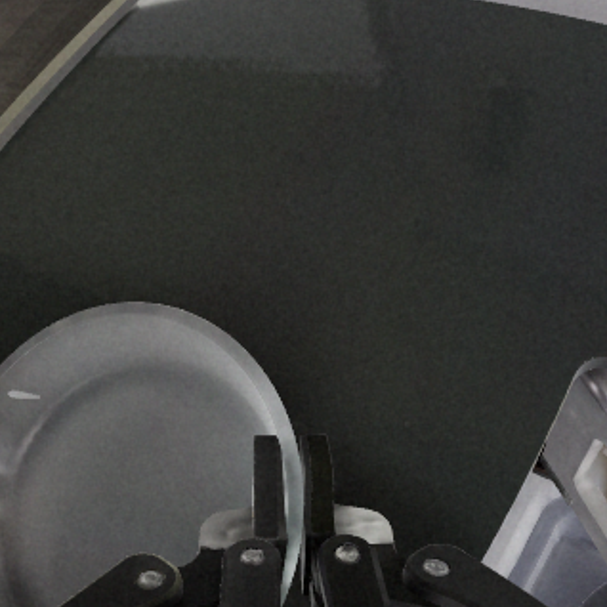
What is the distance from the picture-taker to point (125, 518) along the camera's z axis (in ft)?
0.604

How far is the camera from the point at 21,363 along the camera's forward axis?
19.5 cm

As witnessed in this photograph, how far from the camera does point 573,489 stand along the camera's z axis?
0.277 meters

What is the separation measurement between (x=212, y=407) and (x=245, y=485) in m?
0.027

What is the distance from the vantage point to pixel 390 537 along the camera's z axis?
130 millimetres

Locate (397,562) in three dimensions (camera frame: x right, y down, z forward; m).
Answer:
(0.020, 0.053, 0.124)

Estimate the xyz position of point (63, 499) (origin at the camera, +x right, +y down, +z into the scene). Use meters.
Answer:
(-0.077, 0.065, 0.193)

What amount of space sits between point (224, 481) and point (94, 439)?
0.050 metres

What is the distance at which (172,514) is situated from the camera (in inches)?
7.09

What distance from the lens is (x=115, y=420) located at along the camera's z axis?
0.200 meters

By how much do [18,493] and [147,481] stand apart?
0.053 m

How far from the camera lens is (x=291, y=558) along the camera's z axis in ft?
0.463

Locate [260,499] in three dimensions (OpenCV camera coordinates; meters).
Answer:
(-0.009, 0.044, 0.138)

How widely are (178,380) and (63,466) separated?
50mm

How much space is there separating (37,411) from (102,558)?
57mm

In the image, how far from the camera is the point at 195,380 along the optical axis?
0.197 metres

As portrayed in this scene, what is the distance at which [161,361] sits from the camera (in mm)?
201
